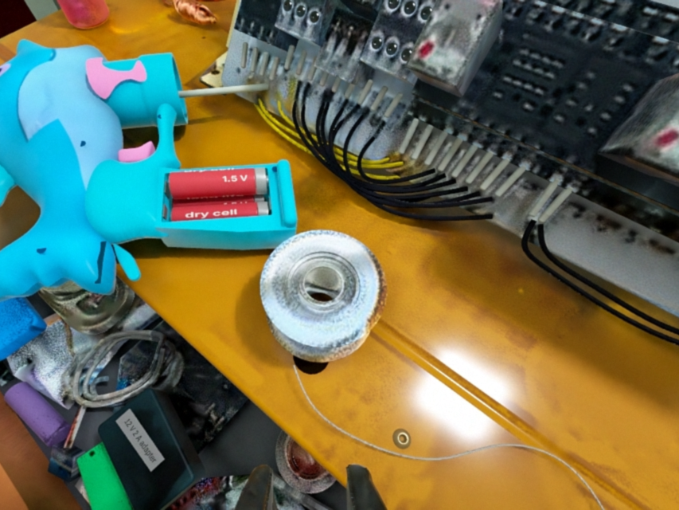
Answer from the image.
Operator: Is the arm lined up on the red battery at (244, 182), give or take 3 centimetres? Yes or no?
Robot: no
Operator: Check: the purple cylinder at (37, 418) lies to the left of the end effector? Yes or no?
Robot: yes
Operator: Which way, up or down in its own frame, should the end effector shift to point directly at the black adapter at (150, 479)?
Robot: In the end effector's frame, pointing straight at the black adapter at (150, 479) requires the gripper to move down.
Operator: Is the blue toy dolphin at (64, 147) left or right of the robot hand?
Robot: To reach the blue toy dolphin at (64, 147), the hand has to go left.
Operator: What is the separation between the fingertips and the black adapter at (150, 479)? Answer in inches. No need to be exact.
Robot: The gap from the gripper tips to the black adapter at (150, 479) is around 7 inches.
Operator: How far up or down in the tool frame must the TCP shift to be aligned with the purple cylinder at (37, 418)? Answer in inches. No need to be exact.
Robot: The TCP, moving up or down in the gripper frame to center on the purple cylinder at (37, 418), needs to go 5 inches down.
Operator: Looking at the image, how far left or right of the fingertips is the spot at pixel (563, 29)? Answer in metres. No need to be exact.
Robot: The lateral move that lines the hand up with the spot at pixel (563, 29) is 0.10 metres to the right.
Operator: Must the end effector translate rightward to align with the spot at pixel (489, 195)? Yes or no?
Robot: yes
